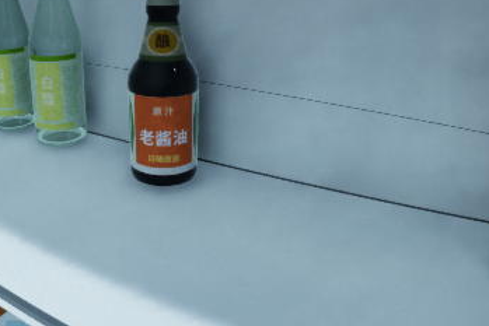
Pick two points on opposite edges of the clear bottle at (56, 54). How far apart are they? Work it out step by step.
Physical span: about 6.3 cm
Endpoints: (29, 56), (82, 53)
Span in pixels = sqrt((82 - 29)^2 + (56 - 53)^2) = 53 px
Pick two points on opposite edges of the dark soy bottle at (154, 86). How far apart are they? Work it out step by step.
Physical span: about 6.7 cm
Endpoints: (127, 86), (198, 86)
Span in pixels = 198 - 127 = 71 px
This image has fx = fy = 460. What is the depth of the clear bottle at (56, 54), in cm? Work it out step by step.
Depth = focal length * physical span / span in pixels = 460 * 6.3 / 53 = 54.7 cm
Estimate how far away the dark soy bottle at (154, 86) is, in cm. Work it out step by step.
Depth = focal length * physical span / span in pixels = 460 * 6.7 / 71 = 43.4 cm
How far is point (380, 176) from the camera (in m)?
0.413
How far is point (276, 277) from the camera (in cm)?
31.4
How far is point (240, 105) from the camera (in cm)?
46.8
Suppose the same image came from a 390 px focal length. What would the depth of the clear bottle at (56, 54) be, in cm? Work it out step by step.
Depth = focal length * physical span / span in pixels = 390 * 6.3 / 53 = 46.4 cm
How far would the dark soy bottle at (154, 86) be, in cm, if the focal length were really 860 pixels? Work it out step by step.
Depth = focal length * physical span / span in pixels = 860 * 6.7 / 71 = 81.2 cm
